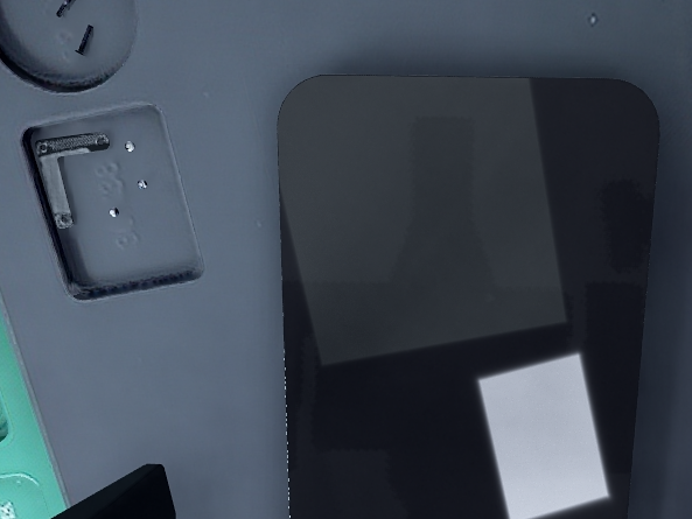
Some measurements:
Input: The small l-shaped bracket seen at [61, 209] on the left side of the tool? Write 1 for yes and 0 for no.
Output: 1
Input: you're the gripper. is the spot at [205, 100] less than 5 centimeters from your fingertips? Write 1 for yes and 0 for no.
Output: 0
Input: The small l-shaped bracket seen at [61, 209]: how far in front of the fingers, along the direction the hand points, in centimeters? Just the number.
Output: 4.2
